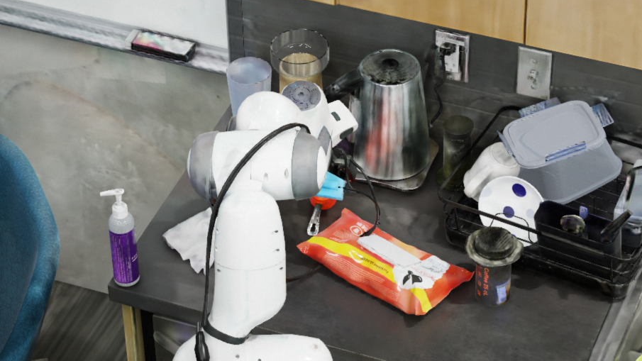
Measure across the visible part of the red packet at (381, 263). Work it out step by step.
Physical size ≈ 27.2 cm
Opposite edges: (319, 233), (446, 295)
Size in pixels = √((446 − 319)² + (295 − 233)²) = 141 px
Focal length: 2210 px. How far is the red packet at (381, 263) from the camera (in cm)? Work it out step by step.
Distance = focal length × physical size / size in pixels = 2210 × 27.2 / 141 = 426.3 cm
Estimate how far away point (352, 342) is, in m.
3.91
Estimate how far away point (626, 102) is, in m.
4.13
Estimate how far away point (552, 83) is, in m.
4.16
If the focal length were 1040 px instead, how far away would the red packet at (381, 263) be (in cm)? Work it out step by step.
Distance = focal length × physical size / size in pixels = 1040 × 27.2 / 141 = 200.6 cm
